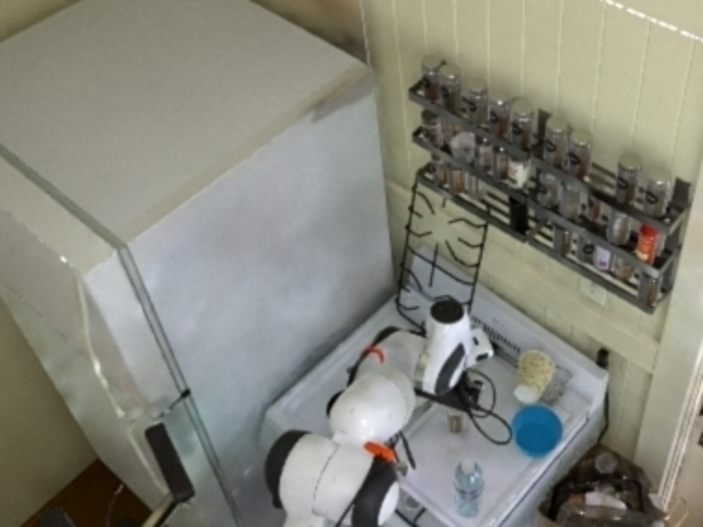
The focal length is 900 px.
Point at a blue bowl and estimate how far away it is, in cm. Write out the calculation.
Location: (536, 438)
Edge pixels: (517, 412), (554, 448)
Apparent size = √((554 - 517)² + (448 - 412)²) = 52 px
Physical size ≈ 11.6 cm
Distance = focal length · physical size / apparent size = 900 · 11.6 / 52 = 200.8 cm
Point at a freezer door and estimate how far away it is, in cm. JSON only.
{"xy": [23, 216], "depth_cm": 167.0}
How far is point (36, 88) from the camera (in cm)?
192.9
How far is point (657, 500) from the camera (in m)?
2.089
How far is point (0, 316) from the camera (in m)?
2.483
